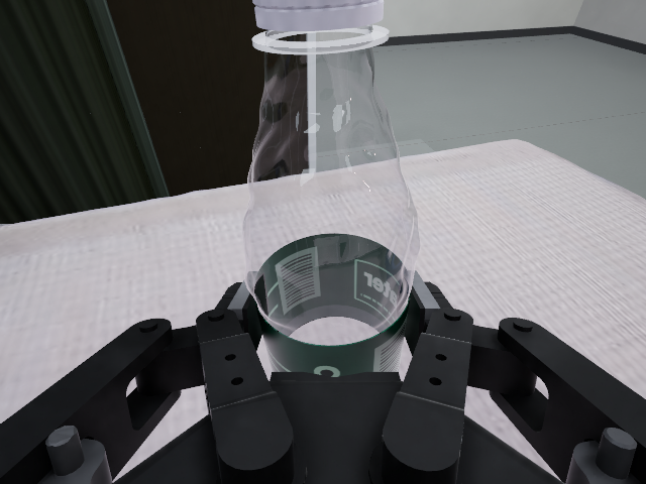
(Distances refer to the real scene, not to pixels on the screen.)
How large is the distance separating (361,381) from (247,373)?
2.6 centimetres

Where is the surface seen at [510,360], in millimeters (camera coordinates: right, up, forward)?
(53, -33, 101)

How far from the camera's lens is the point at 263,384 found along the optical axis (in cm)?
7.4

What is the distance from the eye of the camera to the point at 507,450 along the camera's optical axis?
0.065m

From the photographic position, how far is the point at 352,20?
0.240 ft

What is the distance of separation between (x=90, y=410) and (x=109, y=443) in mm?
12

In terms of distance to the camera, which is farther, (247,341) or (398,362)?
(398,362)

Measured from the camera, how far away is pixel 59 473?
0.223 feet

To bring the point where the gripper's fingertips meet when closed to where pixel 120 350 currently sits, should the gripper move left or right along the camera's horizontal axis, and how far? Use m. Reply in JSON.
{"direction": "left", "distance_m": 0.057}

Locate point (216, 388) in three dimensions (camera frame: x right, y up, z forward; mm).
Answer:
(-21, -30, 73)

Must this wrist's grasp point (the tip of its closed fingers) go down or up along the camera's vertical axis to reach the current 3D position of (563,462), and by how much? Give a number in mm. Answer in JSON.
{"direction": "down", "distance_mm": 28}

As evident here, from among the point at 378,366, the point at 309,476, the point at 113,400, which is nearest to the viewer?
the point at 309,476

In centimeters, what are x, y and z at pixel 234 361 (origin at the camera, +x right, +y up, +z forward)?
(-2.0, -2.7, 8.1)

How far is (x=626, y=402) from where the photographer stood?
0.075m

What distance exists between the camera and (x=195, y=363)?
107mm

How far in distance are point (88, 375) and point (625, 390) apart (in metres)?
0.121

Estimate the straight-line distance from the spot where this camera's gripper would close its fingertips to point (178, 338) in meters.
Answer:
0.066

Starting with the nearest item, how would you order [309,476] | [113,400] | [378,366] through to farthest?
[309,476] < [113,400] < [378,366]

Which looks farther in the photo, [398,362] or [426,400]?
[398,362]

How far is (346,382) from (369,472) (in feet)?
0.079

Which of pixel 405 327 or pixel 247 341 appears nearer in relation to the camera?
pixel 247 341

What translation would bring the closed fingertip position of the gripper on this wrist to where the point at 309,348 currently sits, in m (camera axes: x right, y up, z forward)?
(-0.008, -0.012, -0.037)

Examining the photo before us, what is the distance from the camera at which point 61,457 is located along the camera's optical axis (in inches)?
2.64

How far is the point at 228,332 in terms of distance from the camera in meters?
0.103

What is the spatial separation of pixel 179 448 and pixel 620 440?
0.264 feet

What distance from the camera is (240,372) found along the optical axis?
7.7 centimetres

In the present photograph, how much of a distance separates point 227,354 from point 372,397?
34 mm
